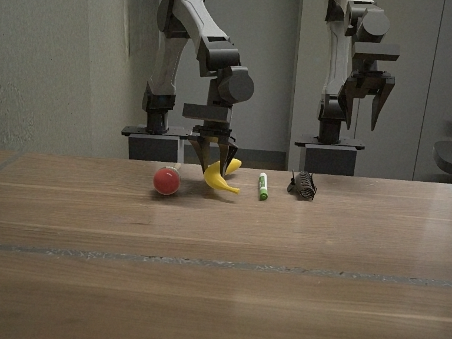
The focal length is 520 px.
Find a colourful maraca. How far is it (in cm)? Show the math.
Location: (166, 180)
Edge pixels: (167, 166), (167, 194)
Span in pixels = 194 - 166 = 28 px
Physical span: about 5.8 cm
Depth = focal length * physical span / span in pixels = 520 * 5.8 / 28 = 107.7 cm
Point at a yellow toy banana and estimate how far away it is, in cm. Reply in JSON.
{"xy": [211, 178], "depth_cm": 108.6}
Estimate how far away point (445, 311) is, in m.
0.742
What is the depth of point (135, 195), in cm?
107.9
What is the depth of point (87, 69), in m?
2.354
